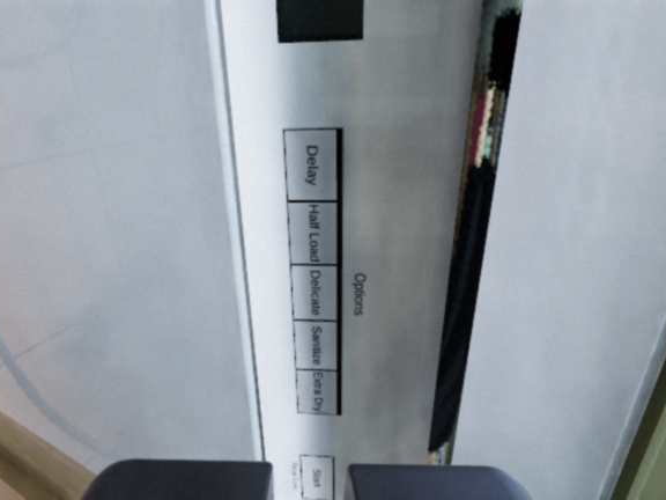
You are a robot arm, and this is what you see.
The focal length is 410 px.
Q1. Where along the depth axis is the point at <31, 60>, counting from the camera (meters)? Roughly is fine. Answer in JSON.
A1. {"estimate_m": 0.13}

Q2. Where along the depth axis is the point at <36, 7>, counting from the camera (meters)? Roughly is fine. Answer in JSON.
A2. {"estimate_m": 0.12}

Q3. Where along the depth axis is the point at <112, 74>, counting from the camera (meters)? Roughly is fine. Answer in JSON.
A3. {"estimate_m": 0.12}

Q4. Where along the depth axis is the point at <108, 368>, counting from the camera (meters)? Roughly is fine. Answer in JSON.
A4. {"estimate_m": 0.19}

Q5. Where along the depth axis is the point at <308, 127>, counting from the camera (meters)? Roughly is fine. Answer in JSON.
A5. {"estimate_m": 0.11}

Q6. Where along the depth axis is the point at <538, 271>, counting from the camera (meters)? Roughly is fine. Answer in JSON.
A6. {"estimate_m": 0.08}

